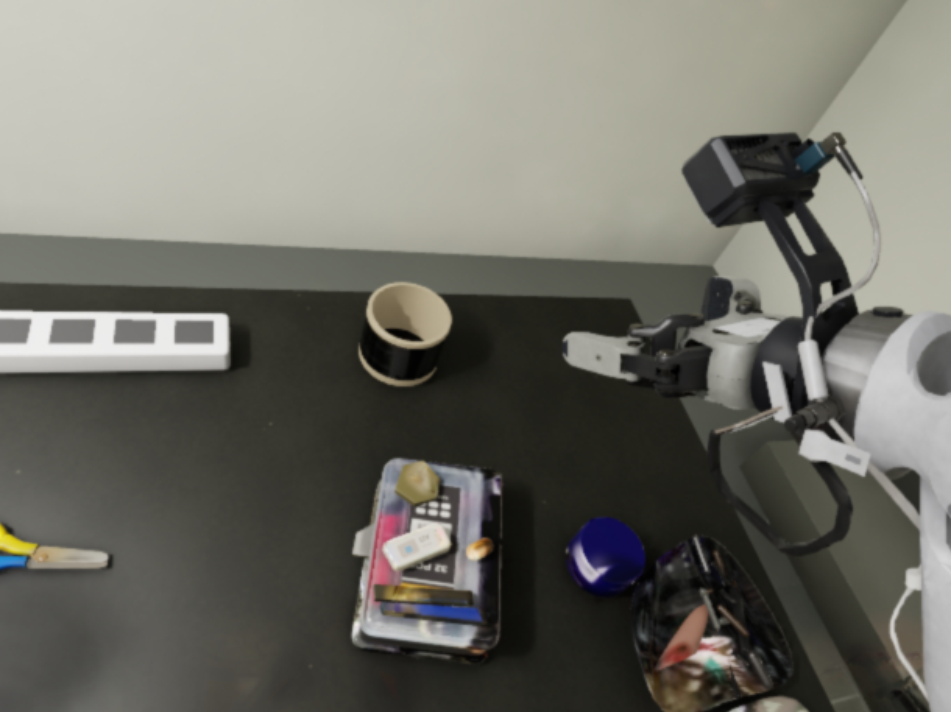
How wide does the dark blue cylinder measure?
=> Looks like 7.5 centimetres.
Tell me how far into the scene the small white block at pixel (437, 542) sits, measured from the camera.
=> Roughly 54.9 centimetres from the viewpoint.
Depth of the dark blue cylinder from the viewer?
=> Approximately 60.3 centimetres.
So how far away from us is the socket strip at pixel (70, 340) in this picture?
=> Approximately 61.0 centimetres.
